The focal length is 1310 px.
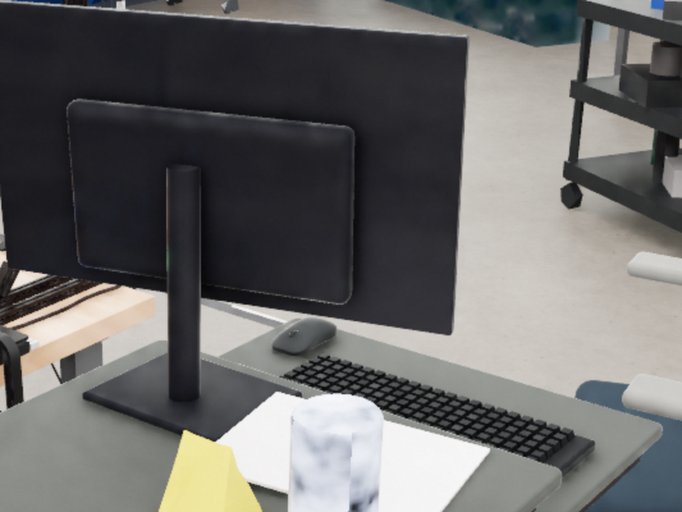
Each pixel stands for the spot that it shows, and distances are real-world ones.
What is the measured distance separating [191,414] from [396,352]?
1.580 feet

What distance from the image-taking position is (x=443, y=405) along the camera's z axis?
1.783m

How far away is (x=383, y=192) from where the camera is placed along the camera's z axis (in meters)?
1.508

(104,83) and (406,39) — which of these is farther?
(104,83)

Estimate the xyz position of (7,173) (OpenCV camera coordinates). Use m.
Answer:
(-0.427, -0.106, 1.664)

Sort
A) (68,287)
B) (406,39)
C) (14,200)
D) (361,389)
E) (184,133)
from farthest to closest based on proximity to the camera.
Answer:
1. (68,287)
2. (361,389)
3. (14,200)
4. (184,133)
5. (406,39)

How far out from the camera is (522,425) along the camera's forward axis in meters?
1.727

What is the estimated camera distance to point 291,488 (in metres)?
1.303

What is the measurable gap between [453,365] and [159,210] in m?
0.583

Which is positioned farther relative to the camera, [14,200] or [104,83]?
[14,200]

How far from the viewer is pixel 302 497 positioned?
1.288 m

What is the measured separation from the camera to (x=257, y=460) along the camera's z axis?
4.908 feet

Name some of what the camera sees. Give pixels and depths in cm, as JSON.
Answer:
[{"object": "computer mouse", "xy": [292, 337], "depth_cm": 198.4}]

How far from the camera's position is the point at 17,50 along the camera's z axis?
5.205ft

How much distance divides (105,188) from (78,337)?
2.169 ft

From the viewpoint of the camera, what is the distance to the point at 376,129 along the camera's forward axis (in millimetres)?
1479

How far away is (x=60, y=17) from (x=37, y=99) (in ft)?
0.374

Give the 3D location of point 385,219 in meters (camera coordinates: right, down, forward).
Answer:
(0.052, -0.042, 1.521)
